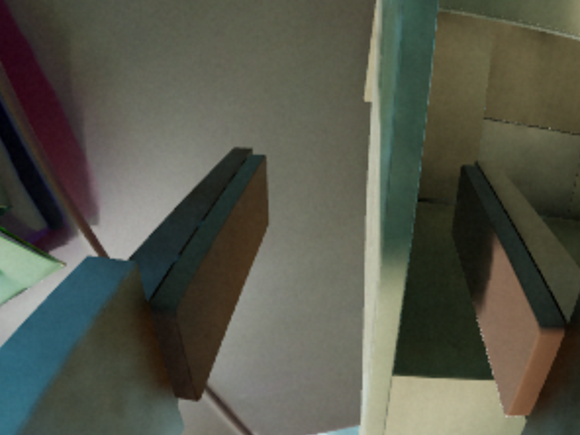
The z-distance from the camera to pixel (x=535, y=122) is 17.0 cm.
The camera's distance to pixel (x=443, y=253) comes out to 15.6 cm.
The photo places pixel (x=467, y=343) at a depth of 11.4 cm.
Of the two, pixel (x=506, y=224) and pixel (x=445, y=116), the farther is pixel (x=445, y=116).
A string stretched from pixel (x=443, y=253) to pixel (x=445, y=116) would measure 5.8 cm.
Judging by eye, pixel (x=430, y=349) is 11.2 cm from the camera.
